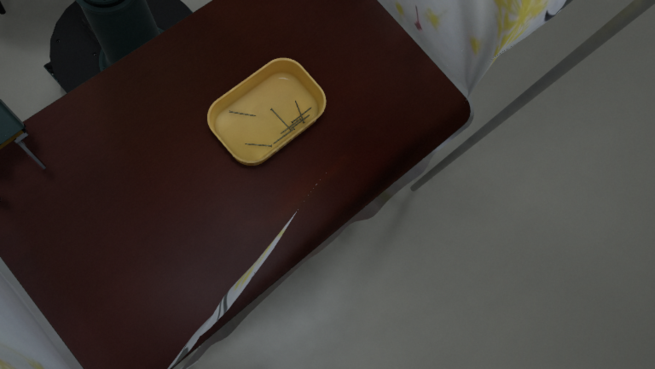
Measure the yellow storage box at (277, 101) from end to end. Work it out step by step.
Physical size ≈ 24.5 cm
Endpoints: (222, 144), (311, 76)
Size in the image = √((311 − 222)² + (144 − 76)²) = 112 px
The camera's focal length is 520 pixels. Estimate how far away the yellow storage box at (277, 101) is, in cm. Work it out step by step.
Depth = focal length × physical size ÷ size in the image = 520 × 24.5 ÷ 112 = 113.8 cm
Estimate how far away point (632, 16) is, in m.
0.812
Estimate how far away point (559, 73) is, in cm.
100.7
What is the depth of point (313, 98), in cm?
119.0
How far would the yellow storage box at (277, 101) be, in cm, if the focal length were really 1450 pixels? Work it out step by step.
Depth = focal length × physical size ÷ size in the image = 1450 × 24.5 ÷ 112 = 317.2 cm
